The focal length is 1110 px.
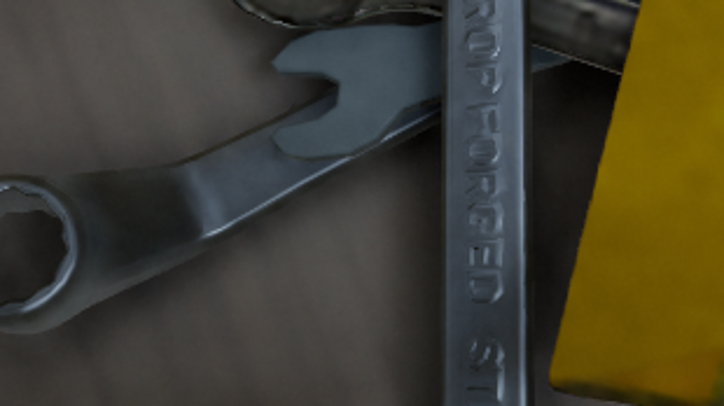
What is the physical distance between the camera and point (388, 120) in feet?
0.59

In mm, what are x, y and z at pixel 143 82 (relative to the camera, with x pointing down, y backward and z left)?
(-21, -201, 38)

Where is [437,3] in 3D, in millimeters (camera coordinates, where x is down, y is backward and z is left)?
(-32, -176, -12)

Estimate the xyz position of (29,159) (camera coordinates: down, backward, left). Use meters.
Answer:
(-0.007, -0.201, 0.056)

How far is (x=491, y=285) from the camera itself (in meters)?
0.17

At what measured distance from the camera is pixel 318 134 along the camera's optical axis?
0.596ft

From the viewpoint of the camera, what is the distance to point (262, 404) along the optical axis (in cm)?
18.5

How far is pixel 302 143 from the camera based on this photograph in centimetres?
18.2

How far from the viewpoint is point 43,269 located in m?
0.20

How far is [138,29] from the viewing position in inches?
8.01

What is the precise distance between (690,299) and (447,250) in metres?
0.04

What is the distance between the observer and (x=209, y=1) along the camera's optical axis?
0.20 meters

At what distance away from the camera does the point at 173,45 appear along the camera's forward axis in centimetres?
20.2
